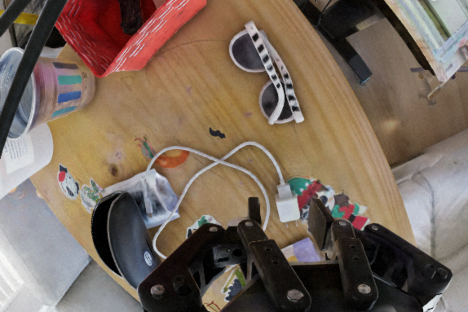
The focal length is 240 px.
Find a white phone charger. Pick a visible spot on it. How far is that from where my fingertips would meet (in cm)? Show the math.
Where the fingertips would meet: at (282, 209), depth ≈ 17.4 cm
White phone charger: at (288, 214), depth ≈ 29.0 cm
Ahead = object depth - fingertip depth = 29.0 - 17.4 = 11.6 cm
Right of the fingertips ≈ 1.7 cm
Down from the fingertips ≈ 1.7 cm
Straight-line distance = √(ahead² + right² + down²) = √(11.6² + 1.7² + 1.7²) = 11.8 cm
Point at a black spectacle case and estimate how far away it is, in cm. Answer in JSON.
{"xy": [132, 236], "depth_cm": 25.6}
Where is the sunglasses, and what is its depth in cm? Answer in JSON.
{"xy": [261, 54], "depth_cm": 22.0}
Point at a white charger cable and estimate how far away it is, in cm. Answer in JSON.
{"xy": [150, 164], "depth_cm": 27.3}
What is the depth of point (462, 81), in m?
1.031
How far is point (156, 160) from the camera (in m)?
0.289
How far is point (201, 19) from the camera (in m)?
0.222
